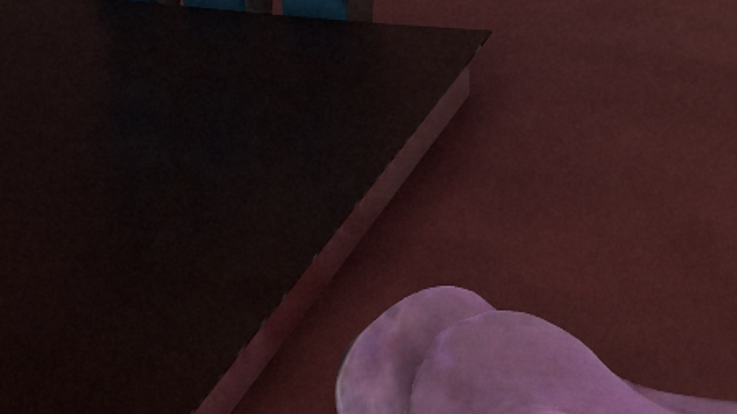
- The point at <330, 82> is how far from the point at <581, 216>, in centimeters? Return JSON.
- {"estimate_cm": 8.3}
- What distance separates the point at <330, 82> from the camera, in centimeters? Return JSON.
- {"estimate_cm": 48.3}
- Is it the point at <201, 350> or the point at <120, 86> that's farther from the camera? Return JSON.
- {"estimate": "point at <120, 86>"}
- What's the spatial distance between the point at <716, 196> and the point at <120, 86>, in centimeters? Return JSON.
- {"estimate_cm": 17.1}
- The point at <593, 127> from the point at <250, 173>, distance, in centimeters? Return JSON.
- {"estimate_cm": 11.7}
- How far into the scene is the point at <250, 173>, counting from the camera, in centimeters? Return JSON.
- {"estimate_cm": 43.5}
